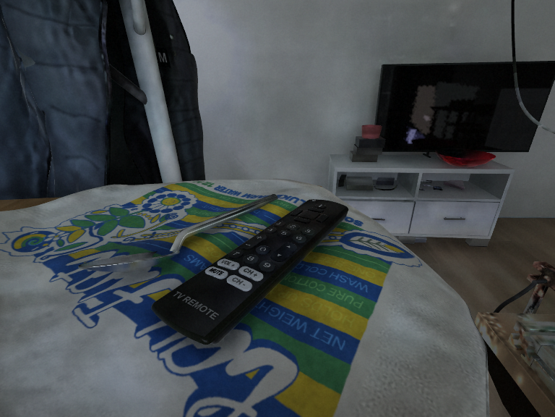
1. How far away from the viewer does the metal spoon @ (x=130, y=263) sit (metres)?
0.132
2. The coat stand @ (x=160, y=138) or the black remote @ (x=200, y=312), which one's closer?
black remote
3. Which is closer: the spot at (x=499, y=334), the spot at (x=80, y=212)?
spot at (x=80, y=212)
